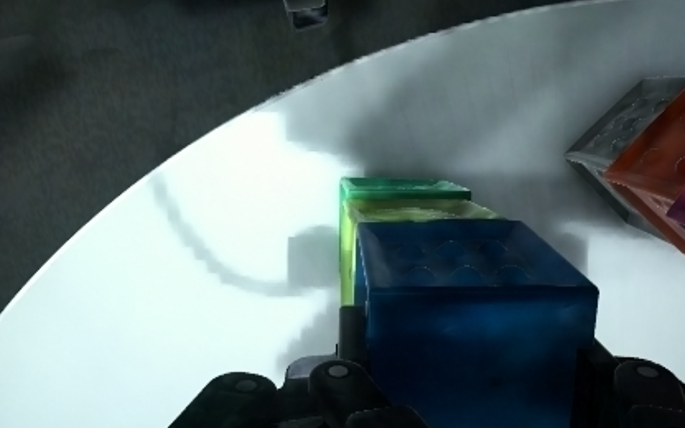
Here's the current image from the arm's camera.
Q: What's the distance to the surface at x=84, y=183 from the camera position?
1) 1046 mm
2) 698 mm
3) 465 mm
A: 1) 1046 mm
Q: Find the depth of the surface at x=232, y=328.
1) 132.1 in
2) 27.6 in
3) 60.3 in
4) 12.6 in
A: 4) 12.6 in
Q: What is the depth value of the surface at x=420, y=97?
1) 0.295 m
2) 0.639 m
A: 1) 0.295 m
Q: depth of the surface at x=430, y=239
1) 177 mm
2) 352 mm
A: 1) 177 mm
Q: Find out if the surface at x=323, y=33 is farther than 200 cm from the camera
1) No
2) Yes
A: 1) No
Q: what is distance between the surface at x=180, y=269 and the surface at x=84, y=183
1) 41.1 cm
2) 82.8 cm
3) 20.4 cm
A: 2) 82.8 cm
